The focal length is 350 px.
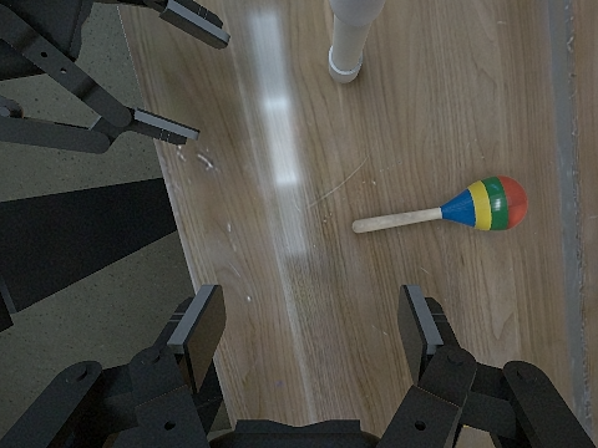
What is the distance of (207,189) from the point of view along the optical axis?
1.404ft

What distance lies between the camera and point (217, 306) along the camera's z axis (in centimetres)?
14.5

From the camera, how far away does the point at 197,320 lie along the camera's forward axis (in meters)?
0.127

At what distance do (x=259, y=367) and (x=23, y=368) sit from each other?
1.552m

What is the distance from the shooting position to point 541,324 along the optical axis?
0.427 metres

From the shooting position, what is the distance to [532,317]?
426mm

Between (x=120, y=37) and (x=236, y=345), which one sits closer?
(x=236, y=345)

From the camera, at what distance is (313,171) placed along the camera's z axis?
41.3 centimetres

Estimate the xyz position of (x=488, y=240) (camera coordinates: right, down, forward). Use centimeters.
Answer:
(23.2, 2.1, 41.1)

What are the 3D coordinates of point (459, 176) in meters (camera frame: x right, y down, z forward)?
(0.189, -0.056, 0.399)

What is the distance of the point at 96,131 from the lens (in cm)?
20.4

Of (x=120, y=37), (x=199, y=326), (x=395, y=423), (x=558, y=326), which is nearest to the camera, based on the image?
(x=395, y=423)

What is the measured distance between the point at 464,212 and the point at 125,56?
129.4 centimetres

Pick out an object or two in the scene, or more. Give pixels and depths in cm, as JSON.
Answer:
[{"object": "colorful maraca", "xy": [503, 210], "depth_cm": 34.5}]

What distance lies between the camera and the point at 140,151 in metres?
1.315

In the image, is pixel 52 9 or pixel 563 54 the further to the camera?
pixel 563 54

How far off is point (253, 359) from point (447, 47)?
441mm

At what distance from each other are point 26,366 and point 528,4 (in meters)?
1.955
